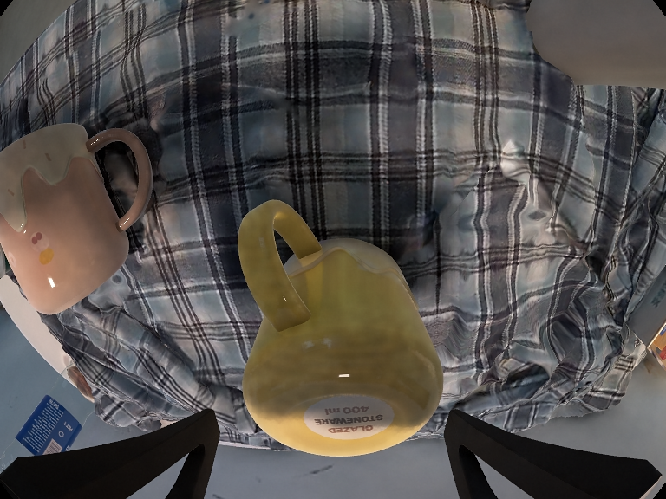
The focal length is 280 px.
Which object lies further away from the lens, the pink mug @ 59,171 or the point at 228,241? The point at 228,241
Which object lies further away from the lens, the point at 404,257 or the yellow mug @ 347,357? The point at 404,257
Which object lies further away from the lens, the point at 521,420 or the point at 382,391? The point at 521,420
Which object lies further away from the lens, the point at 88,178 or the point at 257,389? The point at 88,178
